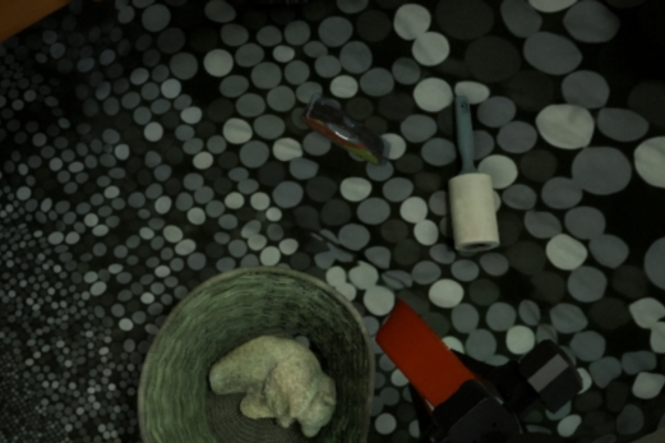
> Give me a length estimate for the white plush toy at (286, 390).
~17.5cm.
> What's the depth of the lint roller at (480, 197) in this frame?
~98.2cm.
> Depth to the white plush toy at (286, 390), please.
~89.5cm.
